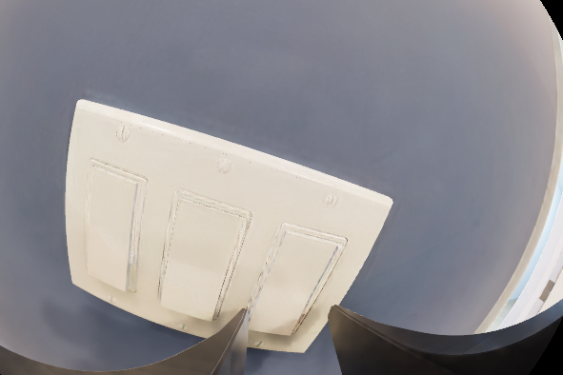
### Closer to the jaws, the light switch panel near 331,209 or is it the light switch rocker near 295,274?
light switch rocker

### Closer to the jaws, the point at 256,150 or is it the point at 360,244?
point at 360,244

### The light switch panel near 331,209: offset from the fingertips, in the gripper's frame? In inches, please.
right by 0.6, then up by 2.0, then forward by 0.7

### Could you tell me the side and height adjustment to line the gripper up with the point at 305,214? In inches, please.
right by 0.2, then up by 2.0

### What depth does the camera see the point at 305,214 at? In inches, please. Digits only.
3.7

